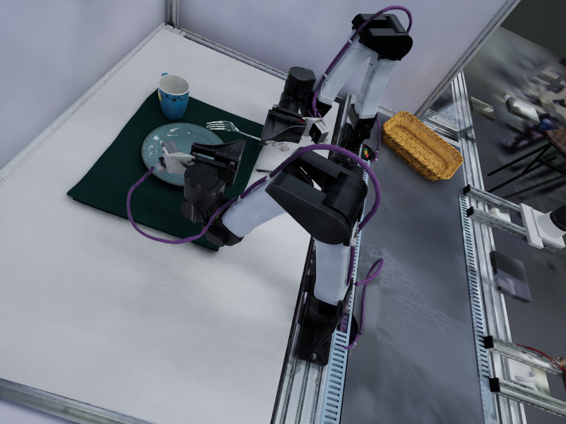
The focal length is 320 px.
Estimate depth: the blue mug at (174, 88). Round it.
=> 90 cm
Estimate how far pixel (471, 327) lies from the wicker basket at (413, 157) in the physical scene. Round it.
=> 56 cm
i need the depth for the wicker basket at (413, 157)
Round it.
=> 109 cm
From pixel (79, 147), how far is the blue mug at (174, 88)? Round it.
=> 30 cm
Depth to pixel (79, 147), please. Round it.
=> 79 cm
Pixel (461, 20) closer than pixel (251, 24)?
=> Yes
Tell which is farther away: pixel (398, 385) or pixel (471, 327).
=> Pixel (471, 327)
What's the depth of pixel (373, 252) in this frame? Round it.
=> 89 cm
